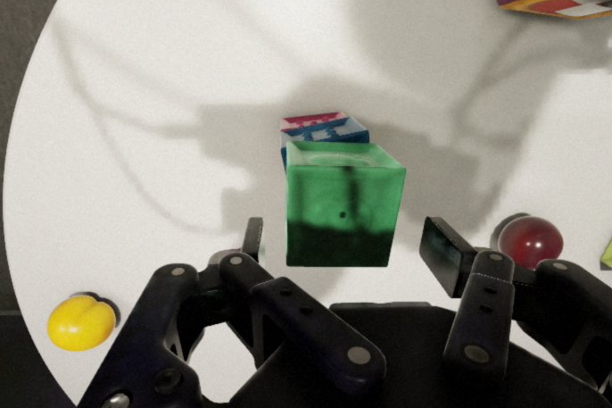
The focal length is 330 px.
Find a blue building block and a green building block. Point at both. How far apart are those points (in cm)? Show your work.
Blue building block: pixel (355, 130), depth ≈ 20.9 cm
Green building block: pixel (336, 207), depth ≈ 16.1 cm
Offset in the image plane ≈ 5.5 cm
Depth offset = 20.9 − 16.1 = 4.8 cm
Distance = √(offset in the image plane² + depth offset²) = √(5.5² + 4.8²) = 7.3 cm
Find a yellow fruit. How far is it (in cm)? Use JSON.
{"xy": [86, 314], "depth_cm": 34.3}
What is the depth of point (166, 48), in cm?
26.5
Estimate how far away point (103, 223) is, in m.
0.33
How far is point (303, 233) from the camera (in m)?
0.17
